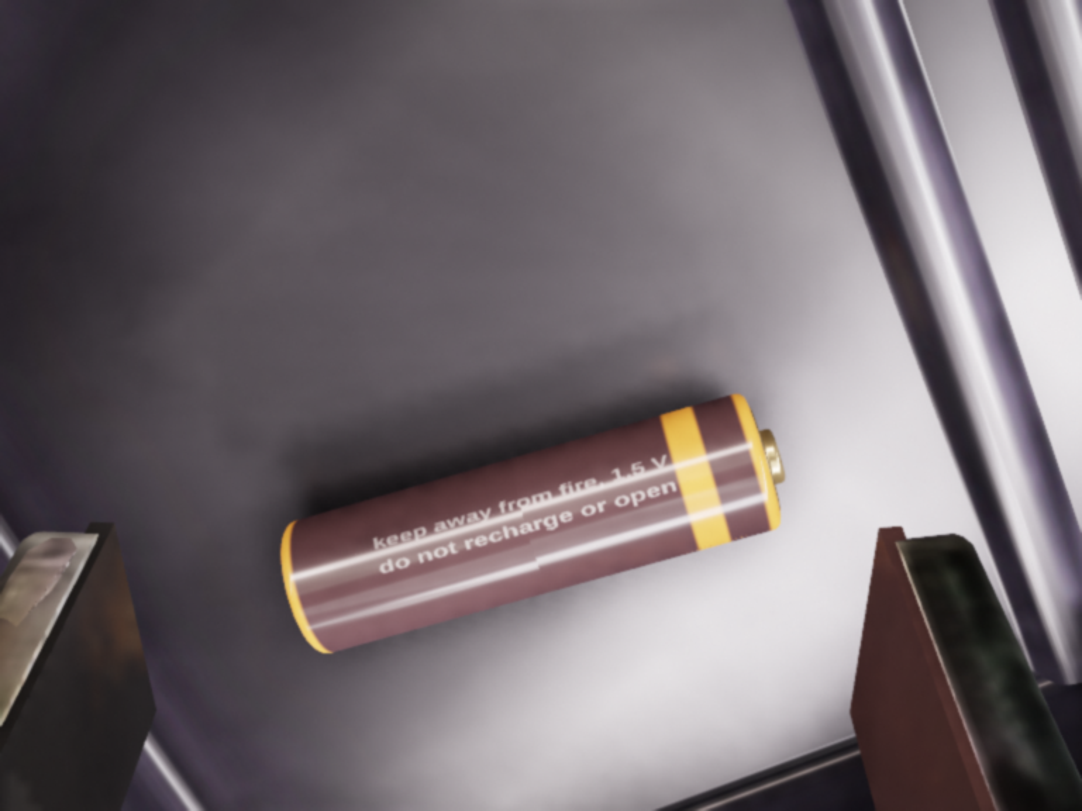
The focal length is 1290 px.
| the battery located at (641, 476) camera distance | 12 cm |
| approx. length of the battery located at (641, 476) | 5 cm |
